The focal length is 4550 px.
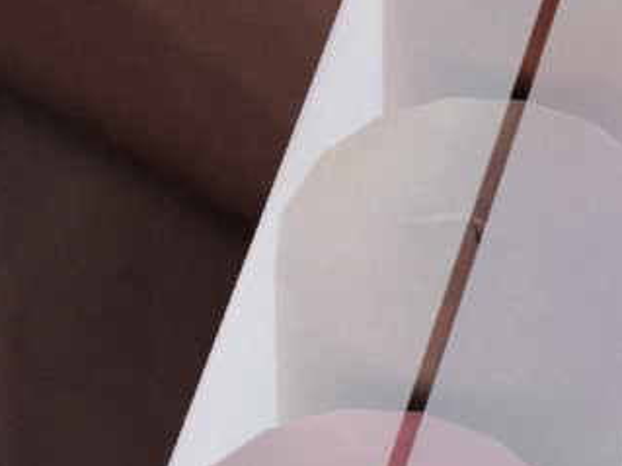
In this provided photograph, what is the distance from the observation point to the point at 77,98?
0.79 meters

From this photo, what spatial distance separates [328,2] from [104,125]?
91 mm

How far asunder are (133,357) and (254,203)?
0.04 meters

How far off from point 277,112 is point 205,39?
1.7cm

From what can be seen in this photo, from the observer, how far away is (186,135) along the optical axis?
0.78 meters

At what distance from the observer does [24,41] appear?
79.1cm

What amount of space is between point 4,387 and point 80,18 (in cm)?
6.4

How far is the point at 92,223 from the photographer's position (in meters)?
0.79

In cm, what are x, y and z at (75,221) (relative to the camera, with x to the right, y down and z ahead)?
(-4.1, -0.2, 78.8)

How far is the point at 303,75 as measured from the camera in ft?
2.42

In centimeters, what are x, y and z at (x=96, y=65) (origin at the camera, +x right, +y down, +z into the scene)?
(-3.7, -2.9, 78.1)

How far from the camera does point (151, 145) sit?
79.0cm

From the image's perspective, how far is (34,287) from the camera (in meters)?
0.78

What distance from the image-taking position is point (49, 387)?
30.01 inches

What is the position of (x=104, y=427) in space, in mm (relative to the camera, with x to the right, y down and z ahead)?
(-34, 32, 756)

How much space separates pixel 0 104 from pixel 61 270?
42mm

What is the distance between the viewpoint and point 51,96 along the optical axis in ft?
2.62
